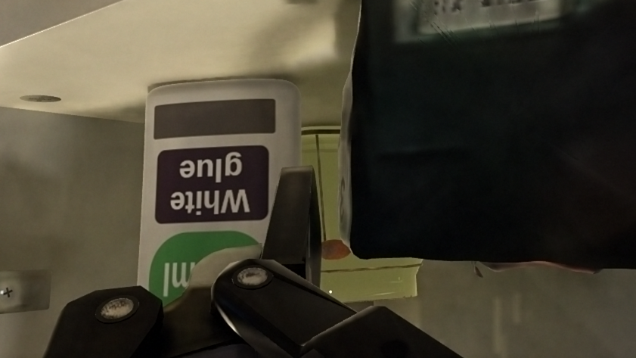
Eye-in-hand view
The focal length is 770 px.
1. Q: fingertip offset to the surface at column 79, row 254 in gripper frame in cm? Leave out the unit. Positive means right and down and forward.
-14.9, +10.0, +13.3
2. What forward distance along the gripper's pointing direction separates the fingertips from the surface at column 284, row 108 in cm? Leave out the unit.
9.6
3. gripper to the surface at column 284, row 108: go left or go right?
left
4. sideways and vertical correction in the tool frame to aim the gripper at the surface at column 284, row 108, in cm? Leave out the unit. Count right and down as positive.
-5.8, +2.1
